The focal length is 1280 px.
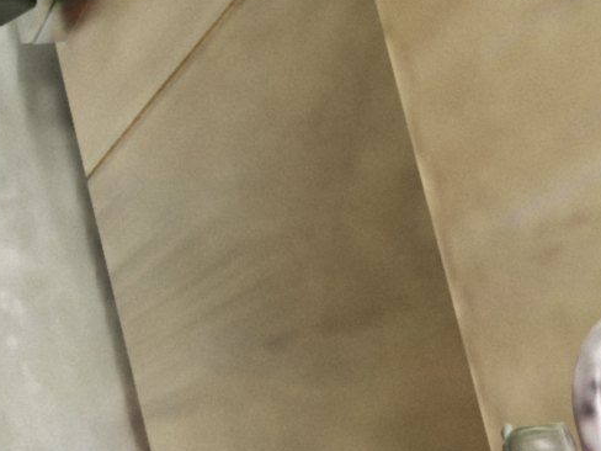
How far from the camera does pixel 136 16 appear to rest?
26.55 inches

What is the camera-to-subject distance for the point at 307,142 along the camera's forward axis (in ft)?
1.66

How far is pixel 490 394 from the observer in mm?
237

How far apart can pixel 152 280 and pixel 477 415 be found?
339 mm

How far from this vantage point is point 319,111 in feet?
1.61

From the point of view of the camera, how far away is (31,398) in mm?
888

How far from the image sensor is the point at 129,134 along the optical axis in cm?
71.7

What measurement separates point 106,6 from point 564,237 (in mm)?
545

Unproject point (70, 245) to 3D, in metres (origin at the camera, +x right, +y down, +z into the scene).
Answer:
(-0.162, 0.015, 0.922)

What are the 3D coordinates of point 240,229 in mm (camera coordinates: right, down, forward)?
(-27, 2, 588)

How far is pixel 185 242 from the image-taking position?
0.66 metres

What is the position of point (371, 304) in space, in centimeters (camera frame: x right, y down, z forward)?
(2.6, 3.0, 47.8)

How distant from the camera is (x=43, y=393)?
891 millimetres

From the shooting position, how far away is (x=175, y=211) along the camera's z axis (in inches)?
26.30
